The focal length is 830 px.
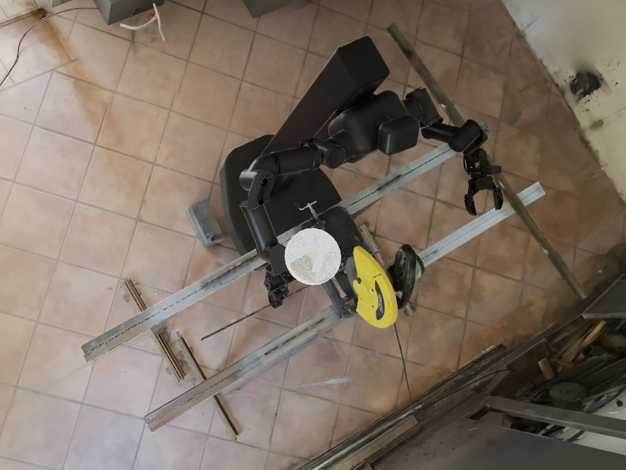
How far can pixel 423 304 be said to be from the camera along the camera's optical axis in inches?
175.17

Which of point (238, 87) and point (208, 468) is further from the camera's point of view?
point (238, 87)

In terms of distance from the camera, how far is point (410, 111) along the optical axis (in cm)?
304.0

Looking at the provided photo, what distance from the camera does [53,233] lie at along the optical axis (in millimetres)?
3941

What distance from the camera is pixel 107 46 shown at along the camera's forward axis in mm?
4266

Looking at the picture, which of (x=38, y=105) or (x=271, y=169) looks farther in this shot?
(x=38, y=105)

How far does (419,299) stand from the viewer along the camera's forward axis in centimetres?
445.0

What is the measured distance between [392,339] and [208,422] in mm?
1061

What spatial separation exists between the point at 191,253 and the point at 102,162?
634 mm

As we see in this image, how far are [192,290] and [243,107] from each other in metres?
1.573

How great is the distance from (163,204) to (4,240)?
0.777m

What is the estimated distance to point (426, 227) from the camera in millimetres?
4575

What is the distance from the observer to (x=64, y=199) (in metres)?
3.999

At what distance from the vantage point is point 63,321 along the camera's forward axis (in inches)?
151.75

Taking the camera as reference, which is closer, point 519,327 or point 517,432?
point 517,432

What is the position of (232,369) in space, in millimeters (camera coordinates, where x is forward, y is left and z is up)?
(3097, 303, -503)

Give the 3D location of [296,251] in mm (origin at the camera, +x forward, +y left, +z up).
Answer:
(1303, 27, -26)

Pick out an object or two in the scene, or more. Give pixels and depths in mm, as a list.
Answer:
- grey rectangular block [207,224]: 4106 mm
